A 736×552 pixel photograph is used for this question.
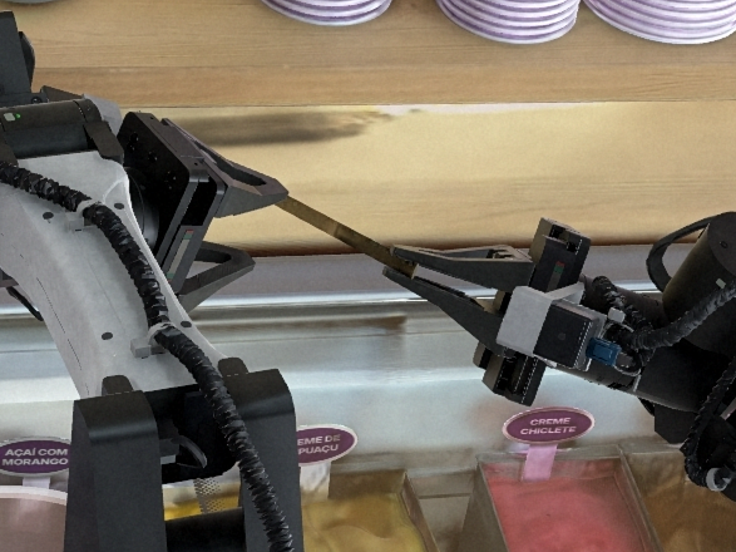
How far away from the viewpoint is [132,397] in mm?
1073

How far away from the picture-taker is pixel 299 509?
3.596ft

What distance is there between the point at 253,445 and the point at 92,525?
7.6cm

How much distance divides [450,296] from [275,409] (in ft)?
1.236

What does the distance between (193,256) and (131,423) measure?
12.66 inches

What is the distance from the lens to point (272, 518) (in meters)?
1.047

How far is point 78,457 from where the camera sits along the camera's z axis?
1.075 metres

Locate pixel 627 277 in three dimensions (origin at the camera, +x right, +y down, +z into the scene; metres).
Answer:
(0.201, 0.001, 1.989)

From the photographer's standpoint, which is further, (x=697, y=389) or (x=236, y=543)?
(x=697, y=389)

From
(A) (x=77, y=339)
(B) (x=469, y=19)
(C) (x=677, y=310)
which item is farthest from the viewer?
(B) (x=469, y=19)

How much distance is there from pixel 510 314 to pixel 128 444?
364mm

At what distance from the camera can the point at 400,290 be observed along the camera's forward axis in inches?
76.36

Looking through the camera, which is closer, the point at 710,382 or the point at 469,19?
the point at 710,382

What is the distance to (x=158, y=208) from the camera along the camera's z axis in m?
1.359

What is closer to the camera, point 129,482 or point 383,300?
point 129,482

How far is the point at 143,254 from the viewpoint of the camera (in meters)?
1.135

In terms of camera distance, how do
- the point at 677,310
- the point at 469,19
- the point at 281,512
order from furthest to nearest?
the point at 469,19 > the point at 677,310 > the point at 281,512

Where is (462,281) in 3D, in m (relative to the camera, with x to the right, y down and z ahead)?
(0.072, 0.004, 1.957)

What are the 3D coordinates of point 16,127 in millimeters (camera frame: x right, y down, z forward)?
(-168, -71, 1232)

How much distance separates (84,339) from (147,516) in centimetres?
9.7

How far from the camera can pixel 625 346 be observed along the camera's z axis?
1.393 m

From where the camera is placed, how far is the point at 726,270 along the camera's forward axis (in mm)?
1410

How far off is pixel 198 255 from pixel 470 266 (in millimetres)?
153
